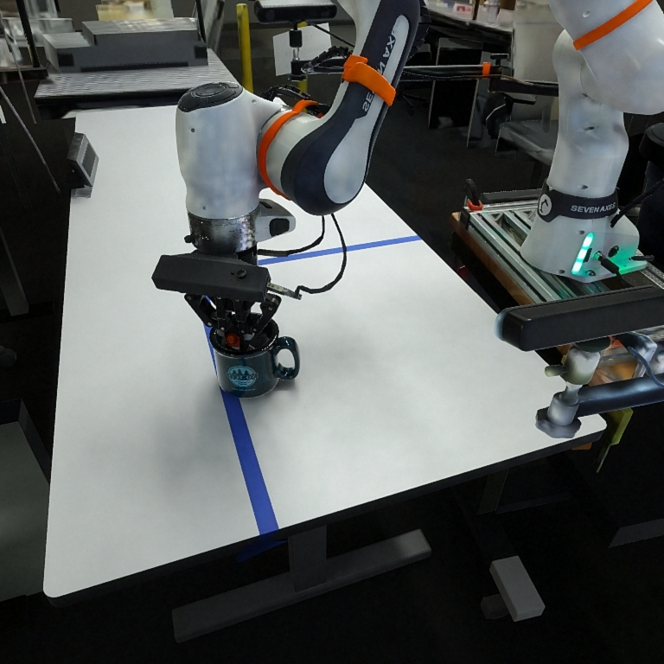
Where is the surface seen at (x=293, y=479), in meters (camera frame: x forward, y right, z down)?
(0.708, -0.050, 0.193)

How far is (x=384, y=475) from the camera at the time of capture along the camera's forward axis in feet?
2.342

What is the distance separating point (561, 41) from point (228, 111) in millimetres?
611

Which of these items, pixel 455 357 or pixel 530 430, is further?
pixel 455 357

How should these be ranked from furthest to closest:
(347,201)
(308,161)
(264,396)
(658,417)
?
(658,417), (264,396), (347,201), (308,161)

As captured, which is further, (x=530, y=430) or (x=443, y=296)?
(x=443, y=296)

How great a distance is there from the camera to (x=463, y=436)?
0.770 metres

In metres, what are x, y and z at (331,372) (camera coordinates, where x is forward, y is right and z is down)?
(0.874, -0.001, 0.065)

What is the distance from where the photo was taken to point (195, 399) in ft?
2.698

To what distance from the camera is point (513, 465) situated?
75.6cm

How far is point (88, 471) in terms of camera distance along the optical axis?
714mm

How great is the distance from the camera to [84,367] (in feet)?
2.878

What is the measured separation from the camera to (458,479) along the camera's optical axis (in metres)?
0.727

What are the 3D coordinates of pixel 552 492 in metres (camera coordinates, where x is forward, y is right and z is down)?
(1.447, 0.590, 0.429)

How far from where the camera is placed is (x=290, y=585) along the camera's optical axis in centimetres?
133.3

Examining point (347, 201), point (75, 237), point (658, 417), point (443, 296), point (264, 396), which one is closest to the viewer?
point (347, 201)

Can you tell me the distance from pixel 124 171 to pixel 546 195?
1.156 metres

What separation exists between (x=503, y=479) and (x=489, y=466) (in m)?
0.666

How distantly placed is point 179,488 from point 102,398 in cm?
22.3

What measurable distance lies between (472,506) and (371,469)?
32.40 inches

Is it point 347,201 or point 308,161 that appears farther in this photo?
point 347,201

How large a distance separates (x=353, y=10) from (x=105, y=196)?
1018 mm

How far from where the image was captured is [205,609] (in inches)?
50.58
